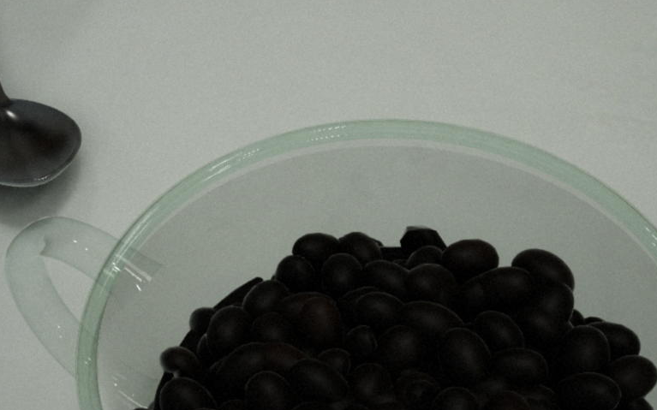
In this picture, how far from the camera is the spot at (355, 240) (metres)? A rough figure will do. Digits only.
0.24

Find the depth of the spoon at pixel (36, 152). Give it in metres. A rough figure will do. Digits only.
0.33

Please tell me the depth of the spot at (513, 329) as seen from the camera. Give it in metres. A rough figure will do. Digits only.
0.22

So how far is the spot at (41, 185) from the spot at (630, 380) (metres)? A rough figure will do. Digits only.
0.16

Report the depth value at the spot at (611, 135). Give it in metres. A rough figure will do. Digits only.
0.34

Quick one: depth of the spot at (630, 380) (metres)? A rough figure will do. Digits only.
0.22

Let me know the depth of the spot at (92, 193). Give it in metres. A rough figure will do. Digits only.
0.33

